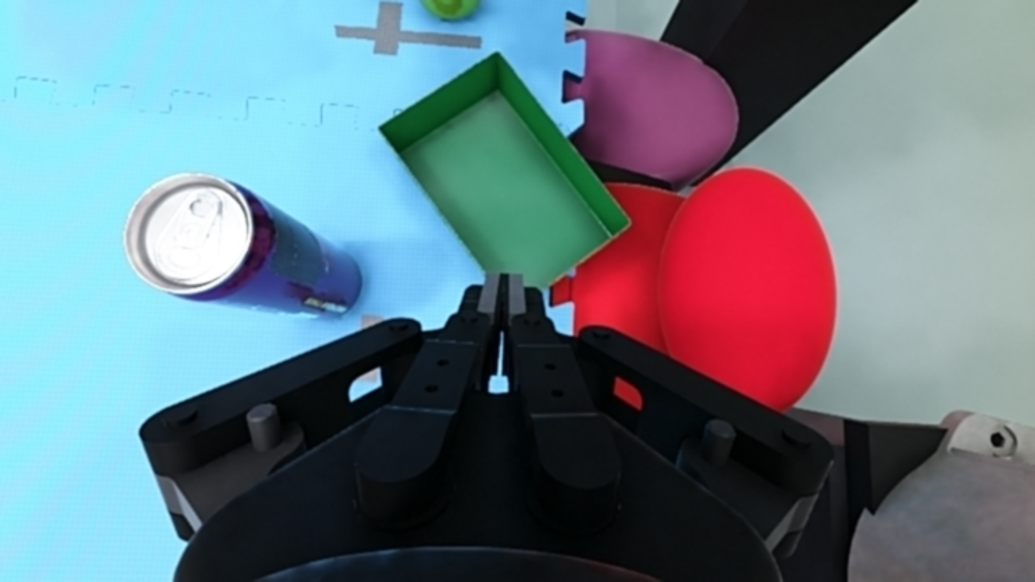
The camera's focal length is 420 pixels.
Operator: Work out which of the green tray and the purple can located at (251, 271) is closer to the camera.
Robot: The purple can.
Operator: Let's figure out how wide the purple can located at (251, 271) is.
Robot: 54 millimetres.
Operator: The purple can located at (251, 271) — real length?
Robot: 137 millimetres.
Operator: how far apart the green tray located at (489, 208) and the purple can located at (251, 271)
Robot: 185 millimetres.
